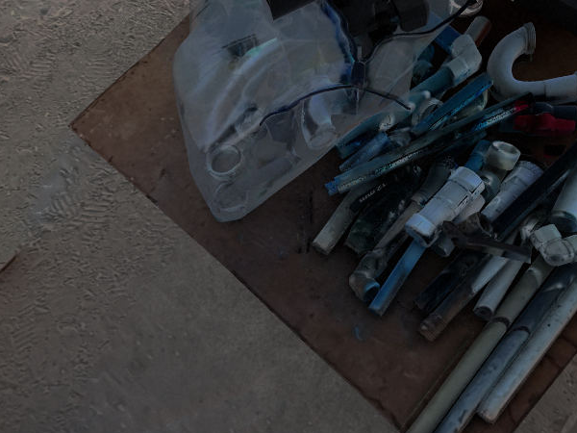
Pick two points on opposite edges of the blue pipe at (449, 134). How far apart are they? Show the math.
True span ≈ 28.0 cm
Edge pixels: (326, 190), (533, 97)
Apparent span = √((533 - 326)² + (190 - 97)²) = 227 px
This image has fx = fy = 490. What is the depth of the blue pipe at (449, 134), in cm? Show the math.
Depth = focal length · true span / apparent span = 490 · 28.0 / 227 = 60.4 cm
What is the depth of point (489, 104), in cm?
68.1
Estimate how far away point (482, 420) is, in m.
0.564
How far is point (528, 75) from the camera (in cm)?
68.5
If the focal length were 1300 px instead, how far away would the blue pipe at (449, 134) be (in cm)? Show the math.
Depth = focal length · true span / apparent span = 1300 · 28.0 / 227 = 160.4 cm
